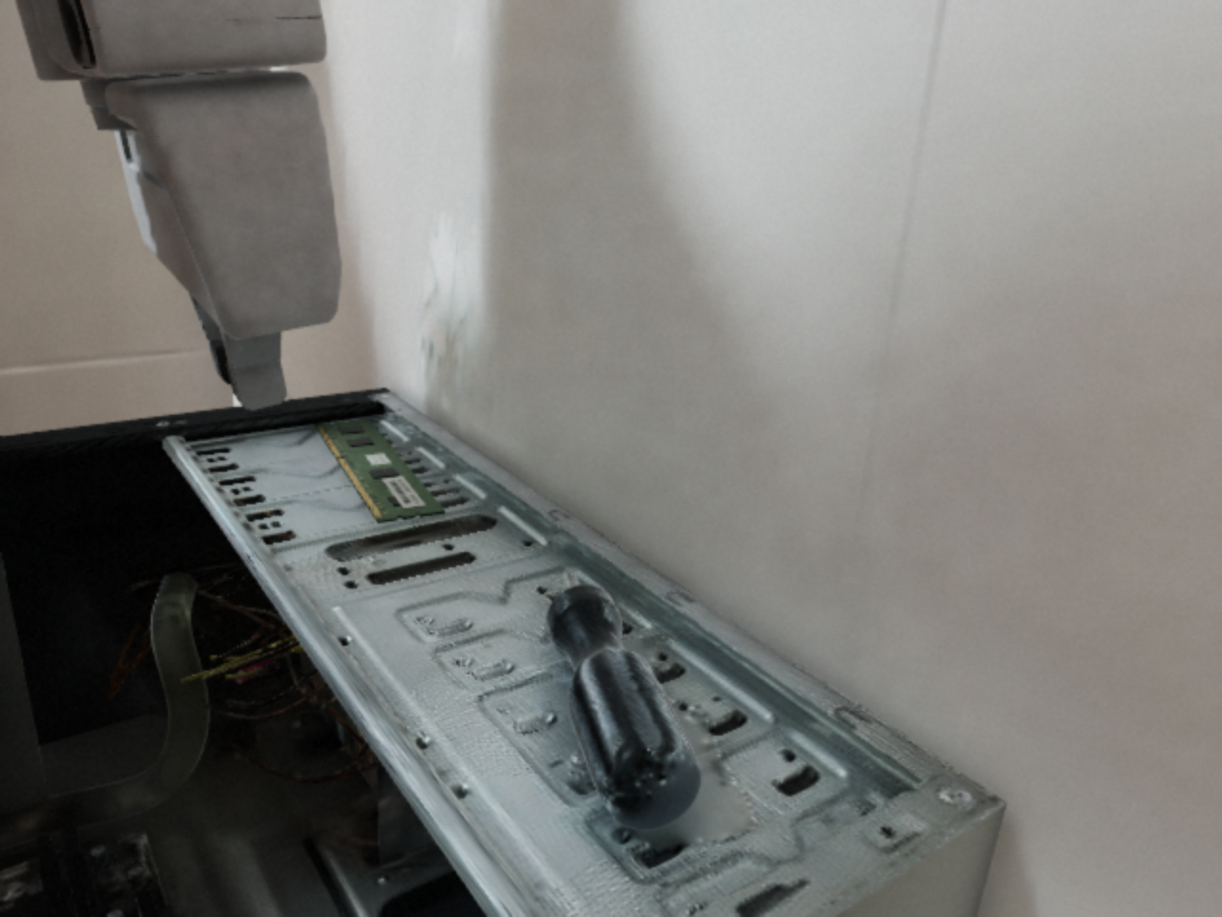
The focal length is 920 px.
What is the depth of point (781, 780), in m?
0.26
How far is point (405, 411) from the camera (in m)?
0.51
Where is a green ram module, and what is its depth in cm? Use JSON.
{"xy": [392, 478], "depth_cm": 43.9}
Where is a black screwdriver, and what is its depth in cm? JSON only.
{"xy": [585, 629], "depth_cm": 29.0}
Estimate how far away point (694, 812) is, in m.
0.25
